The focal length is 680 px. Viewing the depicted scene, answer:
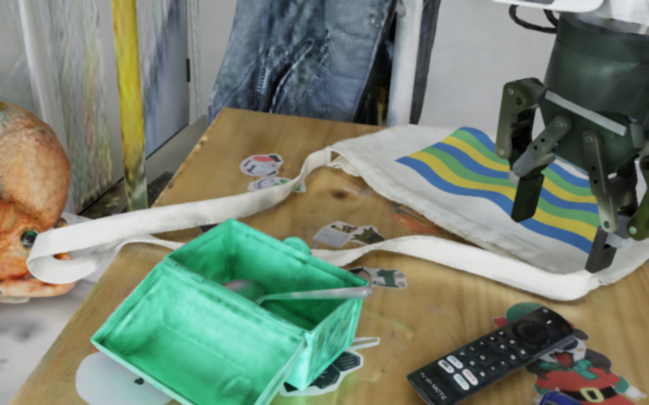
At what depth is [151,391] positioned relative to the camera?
47.6 cm

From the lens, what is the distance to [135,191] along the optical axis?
2.051m

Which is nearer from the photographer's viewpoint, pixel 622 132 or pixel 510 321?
pixel 622 132

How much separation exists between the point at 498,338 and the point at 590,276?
132 millimetres

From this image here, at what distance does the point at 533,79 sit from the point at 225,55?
2.114ft

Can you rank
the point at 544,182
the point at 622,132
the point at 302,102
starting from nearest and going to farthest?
the point at 622,132 → the point at 544,182 → the point at 302,102

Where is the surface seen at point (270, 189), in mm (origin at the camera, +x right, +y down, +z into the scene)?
(-54, -13, 687)

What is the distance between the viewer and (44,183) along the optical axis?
4.347ft

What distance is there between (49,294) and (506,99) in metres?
1.071

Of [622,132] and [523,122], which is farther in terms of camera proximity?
[523,122]

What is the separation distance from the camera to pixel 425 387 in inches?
18.86

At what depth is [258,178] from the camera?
29.87 inches

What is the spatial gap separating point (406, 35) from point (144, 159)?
46.20 inches

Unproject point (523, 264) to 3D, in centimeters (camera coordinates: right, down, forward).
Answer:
(17.8, 5.6, 60.6)

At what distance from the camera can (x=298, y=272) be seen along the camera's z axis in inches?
21.24

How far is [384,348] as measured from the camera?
20.95 inches

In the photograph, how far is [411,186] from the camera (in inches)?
29.56
